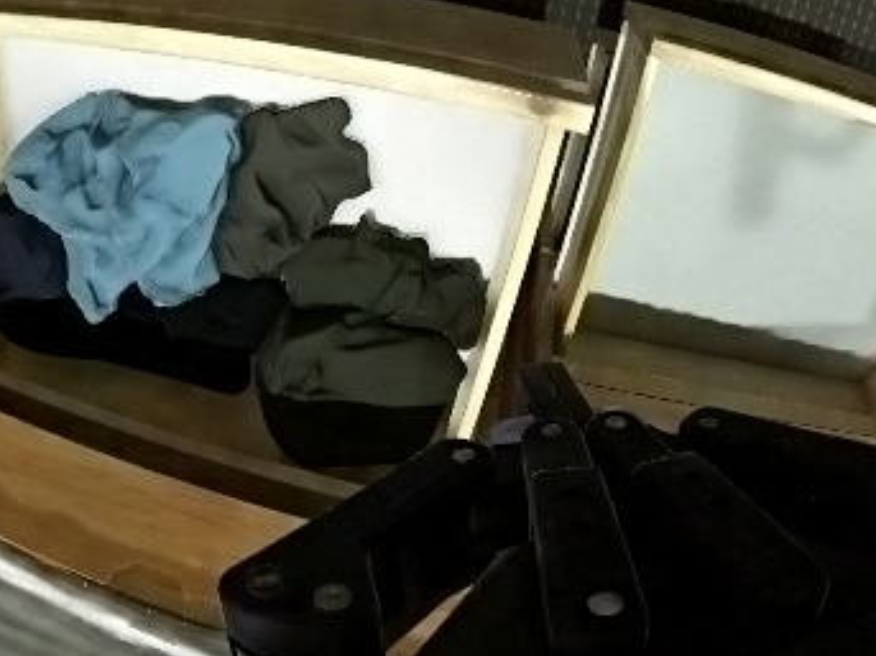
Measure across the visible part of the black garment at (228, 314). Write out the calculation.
True size ≈ 12.6 cm
Endpoints: (156, 311), (278, 317)
Size in pixels = sqrt((278 - 156)^2 + (317 - 311)^2) = 122 px
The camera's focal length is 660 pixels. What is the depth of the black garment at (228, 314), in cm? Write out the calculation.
Depth = focal length * true size / size in pixels = 660 * 12.6 / 122 = 68.2 cm
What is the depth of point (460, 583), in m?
0.11
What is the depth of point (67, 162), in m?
0.61
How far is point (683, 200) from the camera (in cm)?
81.7
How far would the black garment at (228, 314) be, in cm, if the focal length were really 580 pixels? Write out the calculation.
Depth = focal length * true size / size in pixels = 580 * 12.6 / 122 = 59.9 cm
